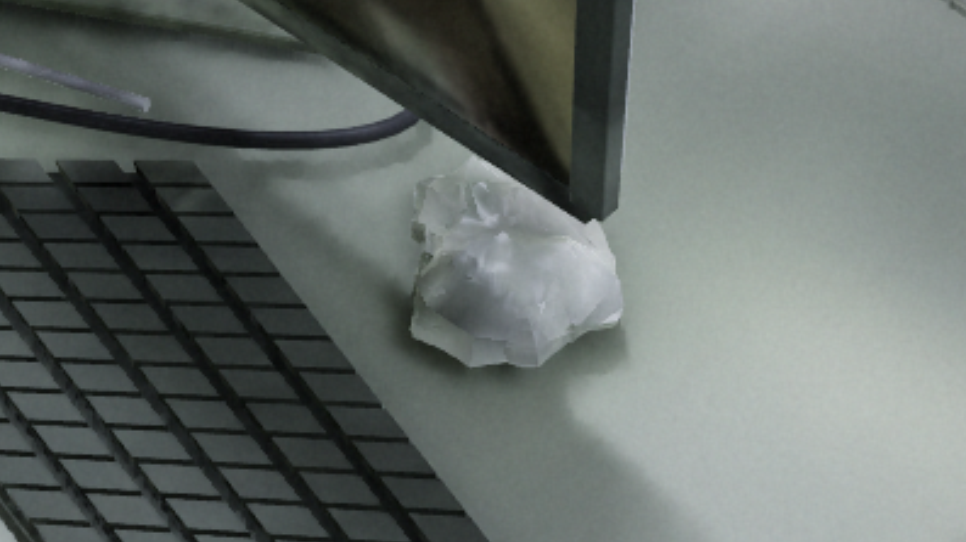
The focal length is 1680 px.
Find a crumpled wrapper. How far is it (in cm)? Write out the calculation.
Position in the image: (480, 253)
Edge pixels: (419, 261), (615, 261)
Span in pixels = 615 - 419 = 196 px
Physical span ≈ 7.5 cm
Depth = focal length × physical span / span in pixels = 1680 × 7.5 / 196 = 64.3 cm
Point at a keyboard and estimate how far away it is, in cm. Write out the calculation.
Position in the image: (52, 346)
Edge pixels: (24, 534), (311, 311)
Span in pixels = √((311 - 24)² + (534 - 311)²) = 363 px
Physical span ≈ 13.2 cm
Depth = focal length × physical span / span in pixels = 1680 × 13.2 / 363 = 61.1 cm
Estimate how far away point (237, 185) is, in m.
0.700
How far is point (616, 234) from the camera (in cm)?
67.9
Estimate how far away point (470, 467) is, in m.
0.622
